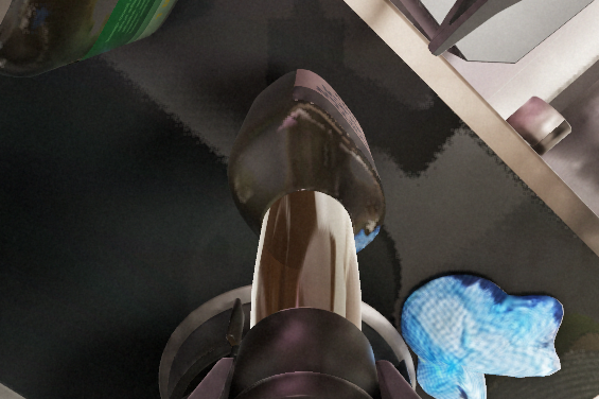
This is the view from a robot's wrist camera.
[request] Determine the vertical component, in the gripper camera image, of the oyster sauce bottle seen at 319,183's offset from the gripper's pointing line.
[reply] up by 19 mm
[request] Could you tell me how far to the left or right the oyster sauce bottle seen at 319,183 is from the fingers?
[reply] right by 5 mm
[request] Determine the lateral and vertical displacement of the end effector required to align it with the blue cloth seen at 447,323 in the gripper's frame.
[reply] right by 112 mm, down by 166 mm
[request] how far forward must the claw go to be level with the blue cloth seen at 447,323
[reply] ~220 mm
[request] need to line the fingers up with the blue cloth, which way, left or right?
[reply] right
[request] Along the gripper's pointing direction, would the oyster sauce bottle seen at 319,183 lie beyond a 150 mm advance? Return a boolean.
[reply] false
